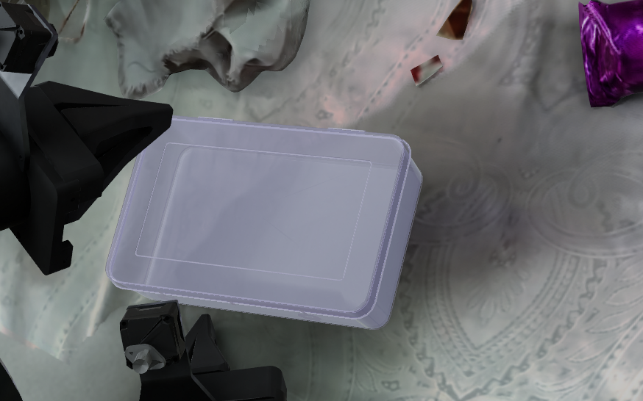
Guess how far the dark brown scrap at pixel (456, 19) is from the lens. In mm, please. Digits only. 1079
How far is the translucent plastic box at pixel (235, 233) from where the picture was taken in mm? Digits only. 1037
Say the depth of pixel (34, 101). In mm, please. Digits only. 994
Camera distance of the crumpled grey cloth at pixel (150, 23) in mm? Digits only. 1127
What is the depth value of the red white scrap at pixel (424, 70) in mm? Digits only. 1074
